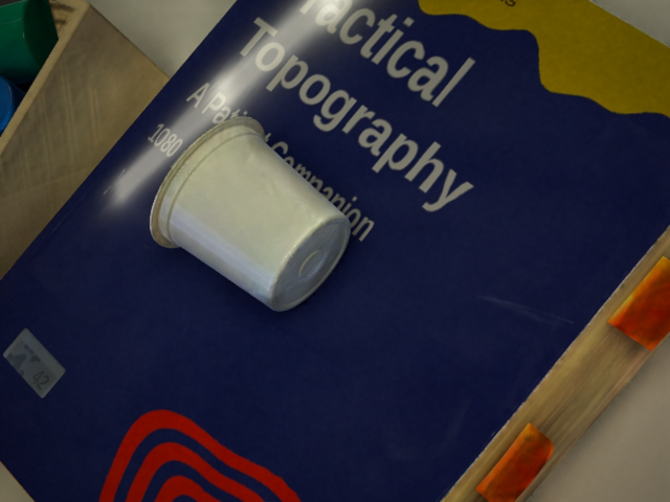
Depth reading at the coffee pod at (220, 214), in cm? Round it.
39 centimeters.

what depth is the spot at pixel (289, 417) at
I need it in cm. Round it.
40 centimeters.

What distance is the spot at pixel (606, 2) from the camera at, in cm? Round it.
46 centimeters.

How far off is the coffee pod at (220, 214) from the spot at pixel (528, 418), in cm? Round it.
11 centimeters.

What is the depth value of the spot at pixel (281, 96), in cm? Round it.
44 centimeters.

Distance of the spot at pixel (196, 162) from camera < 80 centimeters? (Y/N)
Y.

